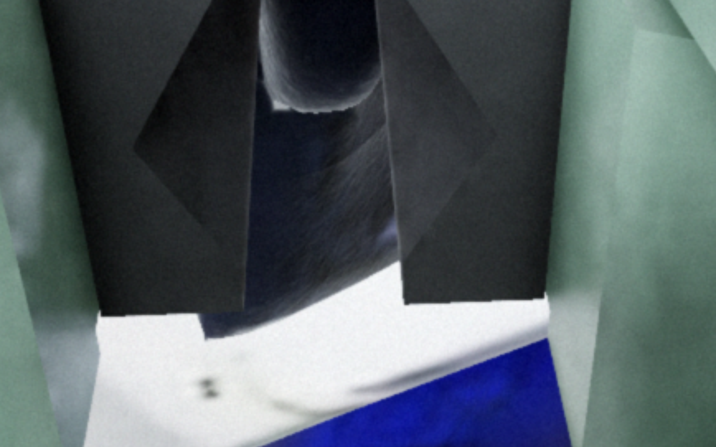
**How far off is the surface at column 324, row 109 from whoever took this picture?
[A] 0.058 metres
[B] 0.107 metres**
[B] 0.107 metres

**How far off is the surface at column 302, row 236 from whoever took this picture?
[A] 0.075 metres
[B] 0.228 metres
[C] 0.131 metres**
[C] 0.131 metres

**How far off is the surface at column 231, row 75 from whoever took this picture?
[A] 0.077 metres
[B] 0.016 metres
[C] 0.008 metres
[D] 0.036 metres**
[A] 0.077 metres

**How far off is the surface at column 373, row 208 from whoever took this picture?
[A] 0.499 metres
[B] 0.076 metres
[C] 0.143 metres
[D] 0.267 metres**
[C] 0.143 metres

**How far off is the surface at column 546, row 221 from whoever took this picture?
[A] 0.125 metres
[B] 0.483 metres
[C] 0.064 metres
[D] 0.246 metres**
[C] 0.064 metres

**How far off is the surface at column 144, row 296 from whoever took this picture?
[A] 0.036 metres
[B] 0.226 metres
[C] 0.122 metres
[D] 0.066 metres**
[D] 0.066 metres

**What's the distance to the surface at column 441, row 141 from the camera position?
[A] 0.116 metres
[B] 0.067 metres**
[B] 0.067 metres

